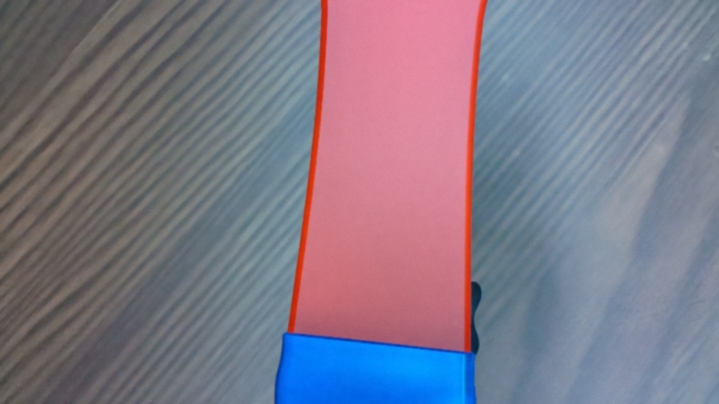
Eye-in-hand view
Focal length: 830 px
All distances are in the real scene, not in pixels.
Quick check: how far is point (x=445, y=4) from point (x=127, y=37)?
Approximately 20.6 centimeters.
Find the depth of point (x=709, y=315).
Approximately 23.1 centimeters.
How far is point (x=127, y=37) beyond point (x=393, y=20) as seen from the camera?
Approximately 18.4 centimeters.
